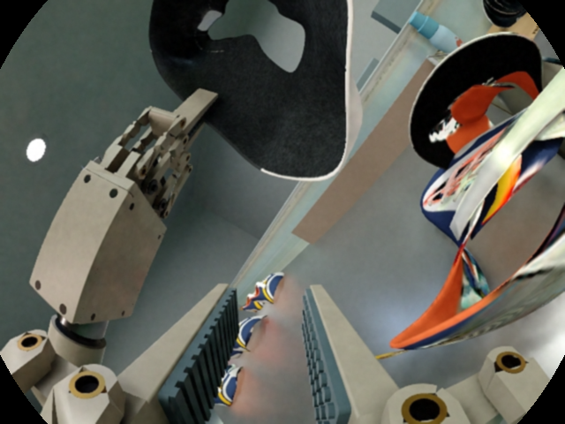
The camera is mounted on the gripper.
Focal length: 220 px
**Question:** distance from camera to the orange lined shoe at <434, 147> in inches?
**Answer:** Roughly 9.0 inches.

**Question:** The divider panel at <363, 164> and point <506, 177>: which of them is farther from the lens?
**Answer:** The divider panel at <363, 164>.

**Question:** What is the depth value of point <83, 271> in inches?
**Answer:** Roughly 2.7 inches.

**Question:** Tell me the distance between the divider panel at <363, 164> and the orange lined shoe at <434, 147>. I need it in inches.
**Answer:** Roughly 16.3 inches.

**Question:** depth of point <303, 203>
I need it in inches.
**Answer:** Roughly 34.4 inches.

